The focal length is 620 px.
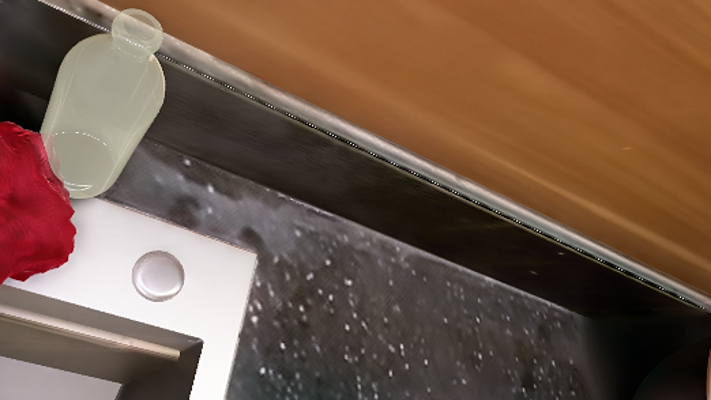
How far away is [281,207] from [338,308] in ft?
0.278

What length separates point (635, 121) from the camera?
35.5 cm

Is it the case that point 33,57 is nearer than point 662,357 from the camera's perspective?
Yes

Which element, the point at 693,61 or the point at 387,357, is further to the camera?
the point at 387,357

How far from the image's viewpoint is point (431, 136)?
0.396 meters

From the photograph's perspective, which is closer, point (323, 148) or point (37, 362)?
point (323, 148)

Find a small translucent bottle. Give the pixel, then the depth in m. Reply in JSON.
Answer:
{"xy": [106, 74], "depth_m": 0.286}

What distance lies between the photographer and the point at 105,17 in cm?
32.6

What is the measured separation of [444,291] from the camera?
20.12 inches

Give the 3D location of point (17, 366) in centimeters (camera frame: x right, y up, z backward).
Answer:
(-27.6, -13.6, -50.6)

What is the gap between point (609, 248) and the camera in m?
0.497

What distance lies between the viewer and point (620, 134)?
0.367 meters

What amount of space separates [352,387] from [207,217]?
156mm

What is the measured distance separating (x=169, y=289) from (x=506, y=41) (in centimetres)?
24.6

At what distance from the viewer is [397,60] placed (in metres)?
0.336

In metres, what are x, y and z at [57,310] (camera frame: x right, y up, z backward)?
(-0.181, -0.068, -0.378)

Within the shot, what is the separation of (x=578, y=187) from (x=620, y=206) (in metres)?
0.041

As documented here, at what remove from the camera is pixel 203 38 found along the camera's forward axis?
0.342 meters
